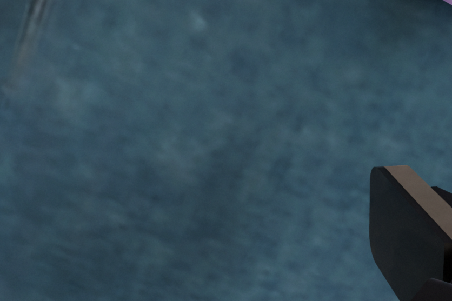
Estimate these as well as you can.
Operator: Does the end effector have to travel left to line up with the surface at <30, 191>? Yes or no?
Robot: Yes.
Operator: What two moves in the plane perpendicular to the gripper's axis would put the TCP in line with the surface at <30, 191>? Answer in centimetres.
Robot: Left 4.9 cm; down 3.1 cm.
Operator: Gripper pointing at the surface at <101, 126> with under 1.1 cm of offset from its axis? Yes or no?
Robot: No.
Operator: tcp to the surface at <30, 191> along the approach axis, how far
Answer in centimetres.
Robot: 7.9 cm.
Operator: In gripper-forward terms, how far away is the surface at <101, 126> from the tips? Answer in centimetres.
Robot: 7.6 cm.
